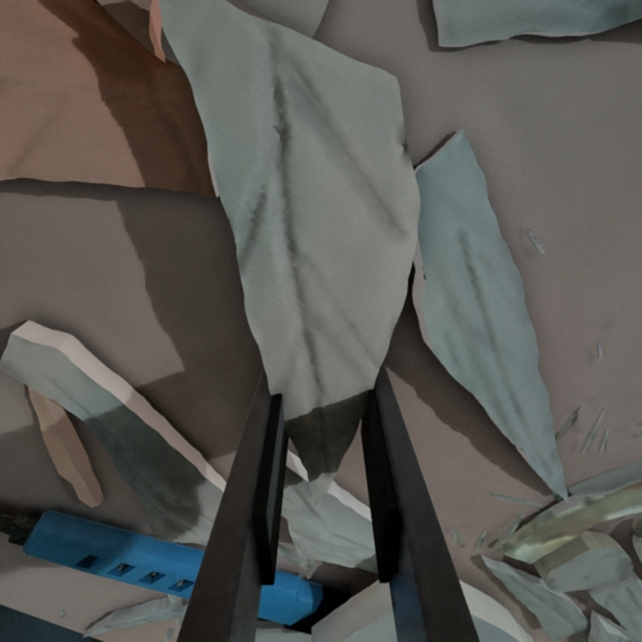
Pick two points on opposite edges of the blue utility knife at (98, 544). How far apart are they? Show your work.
Physical size ≈ 2.4 cm
Opposite edges: (91, 574), (104, 524)
Size in the image = √((104 - 91)² + (574 - 524)²) = 52 px
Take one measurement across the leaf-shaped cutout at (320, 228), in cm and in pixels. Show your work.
Physical size ≈ 4.4 cm
Opposite edges: (236, 253), (420, 199)
Size in the image = √((420 - 236)² + (253 - 199)²) = 192 px
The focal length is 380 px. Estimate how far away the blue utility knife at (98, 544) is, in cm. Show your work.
Distance = focal length · physical size / size in the image = 380 · 2.4 / 52 = 17.5 cm
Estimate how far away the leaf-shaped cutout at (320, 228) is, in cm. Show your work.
Distance = focal length · physical size / size in the image = 380 · 4.4 / 192 = 8.7 cm
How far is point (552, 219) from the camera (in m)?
0.118
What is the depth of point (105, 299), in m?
0.130
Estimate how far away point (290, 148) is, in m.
0.078
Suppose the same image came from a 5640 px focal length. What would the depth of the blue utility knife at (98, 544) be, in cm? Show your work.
Distance = focal length · physical size / size in the image = 5640 · 2.4 / 52 = 260.3 cm
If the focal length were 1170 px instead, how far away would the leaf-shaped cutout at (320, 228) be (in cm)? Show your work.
Distance = focal length · physical size / size in the image = 1170 · 4.4 / 192 = 26.8 cm
